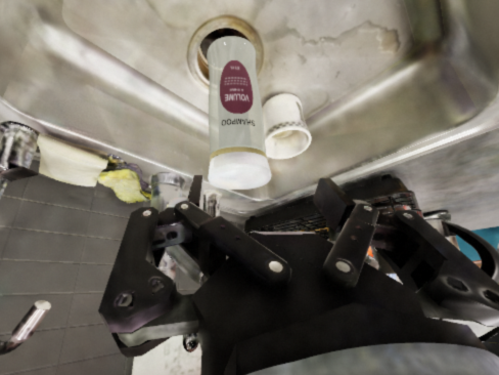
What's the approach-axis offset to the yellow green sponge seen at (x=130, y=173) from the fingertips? 15.7 centimeters
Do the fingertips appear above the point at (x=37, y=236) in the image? yes
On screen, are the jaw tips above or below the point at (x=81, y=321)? above
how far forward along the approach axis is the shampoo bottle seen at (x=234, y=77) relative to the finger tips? 14.9 centimeters
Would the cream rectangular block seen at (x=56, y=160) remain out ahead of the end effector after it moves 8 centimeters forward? yes
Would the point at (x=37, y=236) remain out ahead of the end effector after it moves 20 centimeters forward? no
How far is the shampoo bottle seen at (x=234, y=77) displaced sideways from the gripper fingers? 0.9 centimeters to the left
